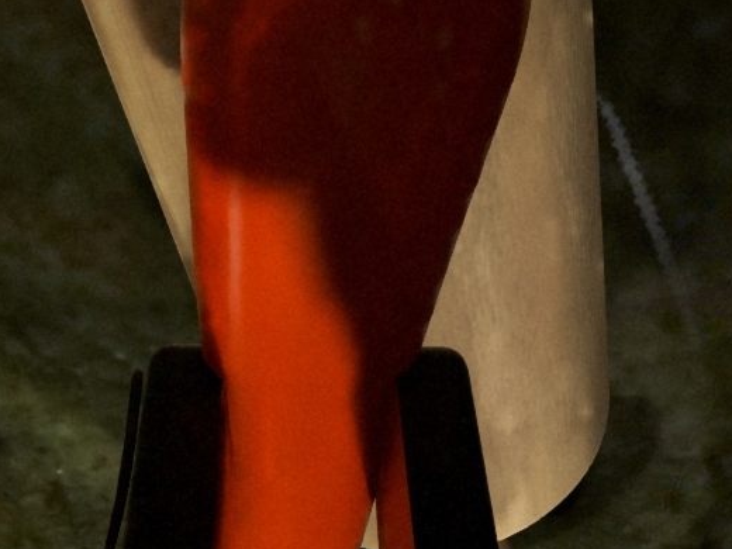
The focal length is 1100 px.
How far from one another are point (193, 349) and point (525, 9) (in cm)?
4.1

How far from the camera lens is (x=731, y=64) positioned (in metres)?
0.195

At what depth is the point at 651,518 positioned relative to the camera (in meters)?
0.294

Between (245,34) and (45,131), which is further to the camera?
(45,131)

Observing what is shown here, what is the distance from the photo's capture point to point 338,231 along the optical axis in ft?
0.254

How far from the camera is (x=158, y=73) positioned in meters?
0.121

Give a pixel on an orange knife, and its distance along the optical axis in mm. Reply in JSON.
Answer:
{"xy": [334, 116], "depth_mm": 70}

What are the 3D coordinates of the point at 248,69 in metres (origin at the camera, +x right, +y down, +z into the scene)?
(-0.007, -0.013, 0.067)

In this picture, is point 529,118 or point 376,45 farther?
point 529,118

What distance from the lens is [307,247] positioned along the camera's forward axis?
0.078 m

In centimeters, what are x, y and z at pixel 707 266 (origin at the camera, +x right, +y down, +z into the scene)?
(6.9, -0.2, 23.1)

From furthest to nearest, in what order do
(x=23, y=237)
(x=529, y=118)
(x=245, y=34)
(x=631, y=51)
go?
(x=23, y=237)
(x=631, y=51)
(x=529, y=118)
(x=245, y=34)

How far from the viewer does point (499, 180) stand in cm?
13.1

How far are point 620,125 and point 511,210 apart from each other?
0.250 ft

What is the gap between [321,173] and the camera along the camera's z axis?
7.3 centimetres

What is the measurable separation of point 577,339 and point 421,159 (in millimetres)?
95

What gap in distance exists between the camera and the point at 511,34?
69 mm

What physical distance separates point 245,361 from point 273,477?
1.7 centimetres
